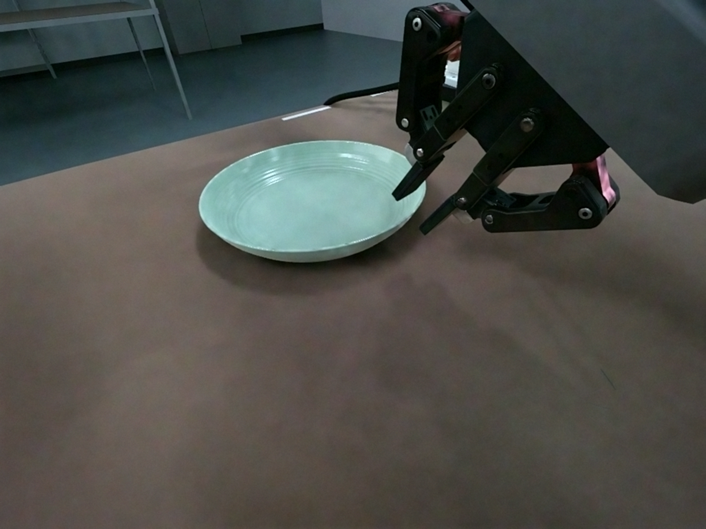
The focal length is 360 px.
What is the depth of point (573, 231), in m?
0.299
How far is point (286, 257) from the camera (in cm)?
26.1
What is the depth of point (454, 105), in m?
0.175
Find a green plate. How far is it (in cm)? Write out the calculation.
Position in the image: (266, 215)
Endpoints: (199, 214), (425, 189)
Span in the image = √((425 - 199)² + (214 - 189)²) = 227 px
Real span ≈ 19.5 cm
Depth = focal length · real span / span in the image = 360 · 19.5 / 227 = 30.9 cm
